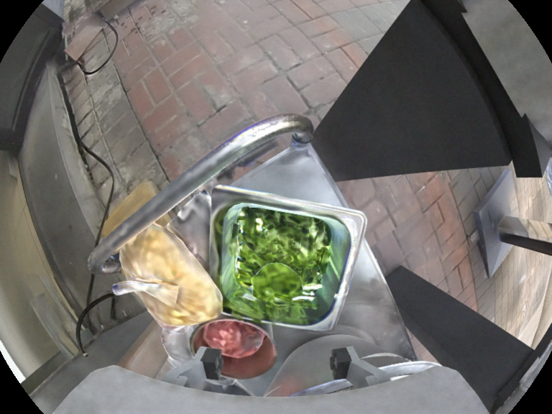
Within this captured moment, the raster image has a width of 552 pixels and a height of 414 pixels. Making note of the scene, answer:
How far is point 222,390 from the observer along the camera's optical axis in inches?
14.44

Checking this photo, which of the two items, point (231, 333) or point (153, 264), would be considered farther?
point (231, 333)

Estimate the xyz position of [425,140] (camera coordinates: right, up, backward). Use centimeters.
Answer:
(15.1, 6.7, -17.2)

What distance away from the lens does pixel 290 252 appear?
25.1 centimetres

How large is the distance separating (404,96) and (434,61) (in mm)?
60

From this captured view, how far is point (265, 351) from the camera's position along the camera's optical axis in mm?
266

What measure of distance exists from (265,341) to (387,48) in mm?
403

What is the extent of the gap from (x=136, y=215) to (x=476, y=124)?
0.29m

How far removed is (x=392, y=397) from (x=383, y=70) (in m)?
0.25

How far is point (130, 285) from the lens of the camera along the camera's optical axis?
0.18 meters

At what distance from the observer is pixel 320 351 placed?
238 mm

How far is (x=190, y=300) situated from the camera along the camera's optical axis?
19.8 centimetres

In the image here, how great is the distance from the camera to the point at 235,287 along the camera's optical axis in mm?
259

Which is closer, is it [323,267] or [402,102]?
[402,102]

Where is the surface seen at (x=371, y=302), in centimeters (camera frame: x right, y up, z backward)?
(15.4, -15.4, -29.9)

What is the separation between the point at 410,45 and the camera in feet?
0.38

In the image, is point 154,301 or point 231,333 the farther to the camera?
point 231,333
